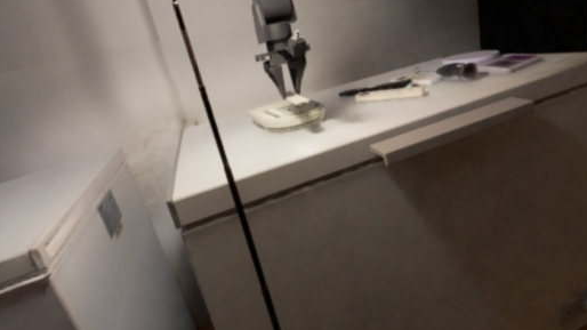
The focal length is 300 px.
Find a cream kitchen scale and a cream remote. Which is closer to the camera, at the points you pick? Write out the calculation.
Cream kitchen scale: pixel (288, 118), depth ≈ 66.2 cm
Cream remote: pixel (397, 95), depth ≈ 73.7 cm
Depths: 66.2 < 73.7
Answer: cream kitchen scale
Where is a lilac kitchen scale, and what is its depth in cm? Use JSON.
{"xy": [499, 65], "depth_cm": 76.7}
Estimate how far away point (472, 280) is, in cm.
71.2
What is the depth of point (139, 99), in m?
1.023
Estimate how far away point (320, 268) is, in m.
0.573
